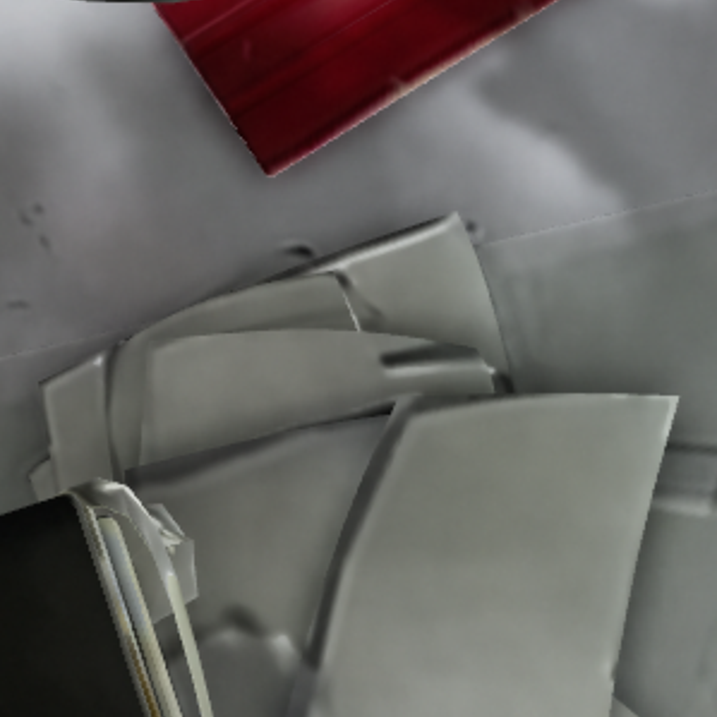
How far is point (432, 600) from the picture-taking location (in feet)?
3.616

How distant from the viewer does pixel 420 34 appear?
3.781 ft

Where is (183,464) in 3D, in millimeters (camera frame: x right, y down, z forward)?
(-45, 27, 1112)

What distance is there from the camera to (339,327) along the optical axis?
1130mm

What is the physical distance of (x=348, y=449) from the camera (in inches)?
43.79

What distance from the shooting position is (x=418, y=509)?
1.107 meters

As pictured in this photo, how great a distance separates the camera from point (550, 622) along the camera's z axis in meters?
1.099

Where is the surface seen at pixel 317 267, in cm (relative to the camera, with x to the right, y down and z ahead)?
(-1.1, -2.4, 113.6)

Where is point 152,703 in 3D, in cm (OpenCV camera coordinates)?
(-4.8, 8.0, 100.9)

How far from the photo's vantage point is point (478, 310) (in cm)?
113.3

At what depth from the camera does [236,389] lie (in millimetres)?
1123

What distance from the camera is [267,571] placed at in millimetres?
1108
